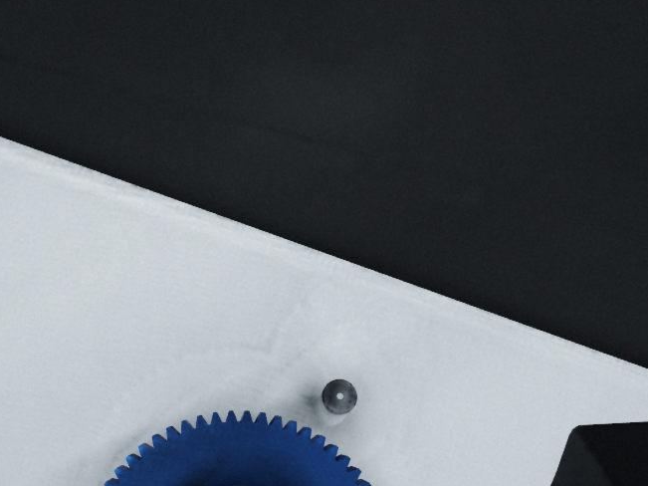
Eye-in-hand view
estimated depth of the spot at [226, 6]:
247 millimetres
range to the spot at [112, 166]:
226 millimetres
distance camera to the spot at [108, 289]:
207 millimetres
est. distance the spot at [249, 277] to the spot at [643, 137]:
119 millimetres
depth reading for the spot at [232, 227]:
217 millimetres
the spot at [331, 189] depth (from camera):
230 millimetres
